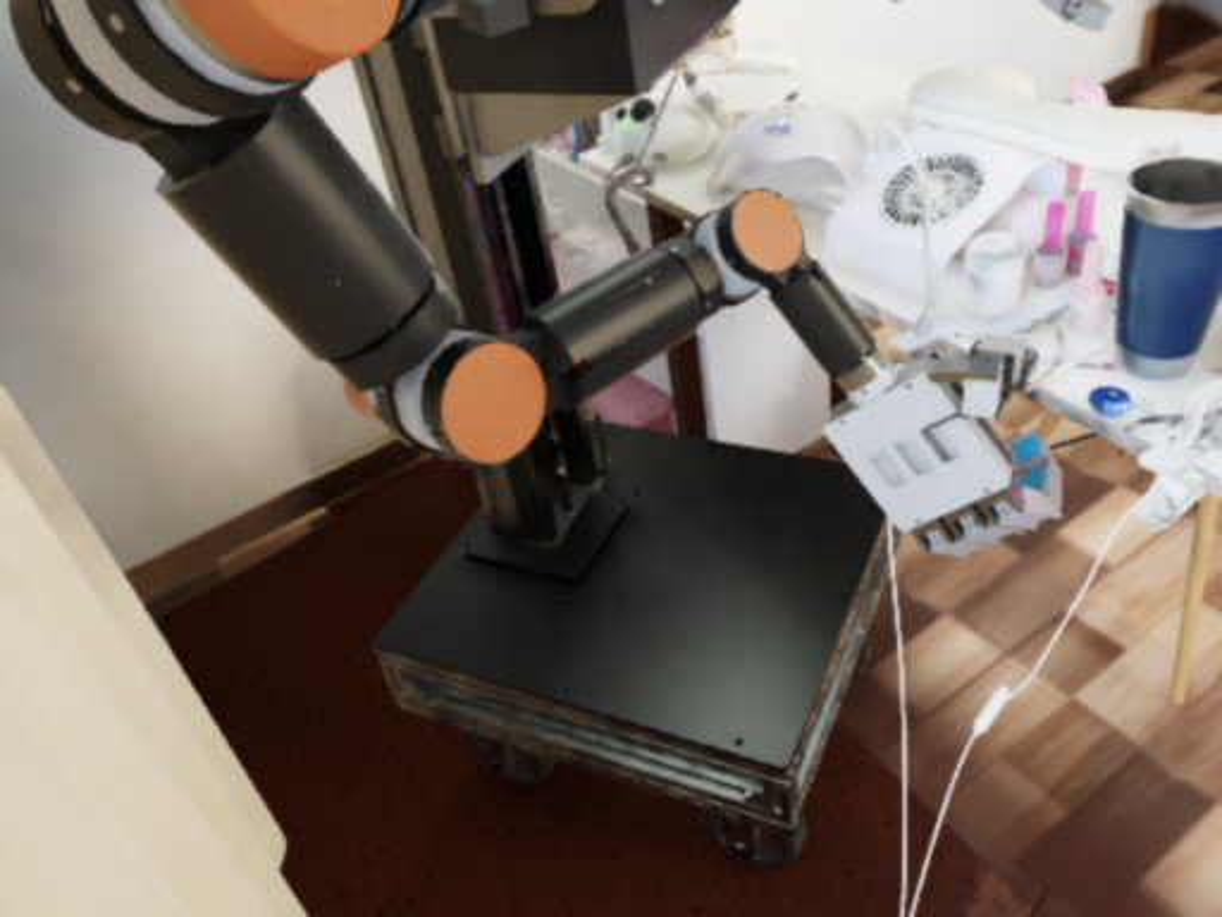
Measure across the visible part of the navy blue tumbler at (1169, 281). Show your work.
True size ≈ 18.5 cm
Opposite edges: (1163, 381), (1178, 158)
Size in the image = √((1178 − 1163)² + (381 − 158)²) = 224 px
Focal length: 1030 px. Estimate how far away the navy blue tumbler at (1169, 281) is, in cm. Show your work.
Distance from the camera = focal length × true size / size in the image = 1030 × 18.5 / 224 = 85.1 cm
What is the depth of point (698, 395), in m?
1.753
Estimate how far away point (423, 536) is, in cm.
206.4
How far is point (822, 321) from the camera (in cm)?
77.9
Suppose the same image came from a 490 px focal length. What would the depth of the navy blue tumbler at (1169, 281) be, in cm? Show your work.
Distance from the camera = focal length × true size / size in the image = 490 × 18.5 / 224 = 40.5 cm
